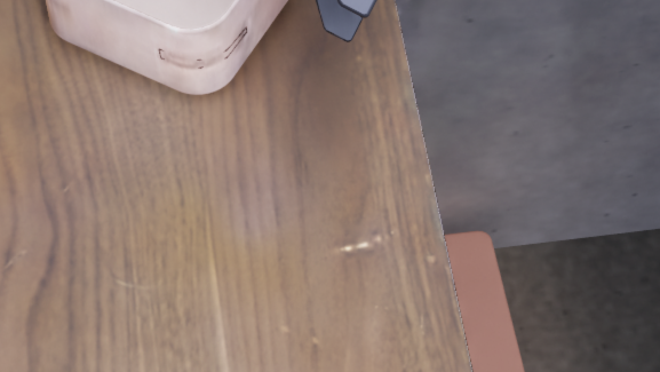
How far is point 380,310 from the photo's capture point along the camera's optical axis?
3.114 feet

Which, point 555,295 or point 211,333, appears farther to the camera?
point 555,295

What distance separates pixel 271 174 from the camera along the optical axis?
0.991 metres

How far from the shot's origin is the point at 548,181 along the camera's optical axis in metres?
1.907

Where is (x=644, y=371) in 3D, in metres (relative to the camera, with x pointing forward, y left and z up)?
(1.913, -0.289, -0.170)

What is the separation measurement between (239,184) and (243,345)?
87mm

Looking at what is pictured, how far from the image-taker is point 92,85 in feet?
3.353

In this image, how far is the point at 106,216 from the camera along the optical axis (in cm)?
97.9

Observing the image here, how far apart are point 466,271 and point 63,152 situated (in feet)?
3.096

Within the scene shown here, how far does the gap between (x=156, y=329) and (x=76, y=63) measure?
15.8 cm

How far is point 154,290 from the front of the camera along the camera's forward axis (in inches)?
37.66

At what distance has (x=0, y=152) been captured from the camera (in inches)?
39.38

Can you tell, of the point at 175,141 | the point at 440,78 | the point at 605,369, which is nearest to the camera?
the point at 175,141

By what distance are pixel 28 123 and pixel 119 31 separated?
63 mm

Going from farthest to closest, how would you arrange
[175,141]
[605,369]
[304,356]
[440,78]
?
1. [605,369]
2. [440,78]
3. [175,141]
4. [304,356]

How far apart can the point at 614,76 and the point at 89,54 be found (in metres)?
0.840

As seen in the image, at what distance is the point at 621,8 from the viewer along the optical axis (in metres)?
1.714

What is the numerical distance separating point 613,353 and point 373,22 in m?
0.945

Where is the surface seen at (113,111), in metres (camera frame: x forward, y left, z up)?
(1.013, 0.105, 0.036)

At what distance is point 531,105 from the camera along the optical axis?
1808mm

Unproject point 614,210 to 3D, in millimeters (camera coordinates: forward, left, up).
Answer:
(1961, -269, -23)

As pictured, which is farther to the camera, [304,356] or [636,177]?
[636,177]

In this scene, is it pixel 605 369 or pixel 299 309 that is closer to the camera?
pixel 299 309
